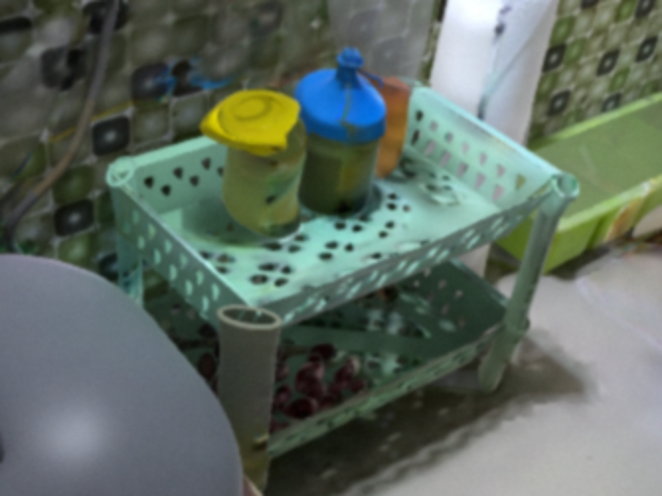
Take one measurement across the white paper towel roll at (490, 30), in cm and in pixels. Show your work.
True span: about 8.1 cm
Edge pixels: (442, 19), (547, 44)
Span in pixels = sqrt((547 - 442)^2 + (44 - 19)^2) = 108 px
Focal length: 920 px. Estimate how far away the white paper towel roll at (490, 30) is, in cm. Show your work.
Distance from the camera = focal length * true span / span in pixels = 920 * 8.1 / 108 = 69.0 cm
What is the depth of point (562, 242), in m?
0.849
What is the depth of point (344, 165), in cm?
62.4
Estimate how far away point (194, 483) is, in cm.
43.7
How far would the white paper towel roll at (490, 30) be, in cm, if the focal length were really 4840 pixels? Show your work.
Distance from the camera = focal length * true span / span in pixels = 4840 * 8.1 / 108 = 363.0 cm
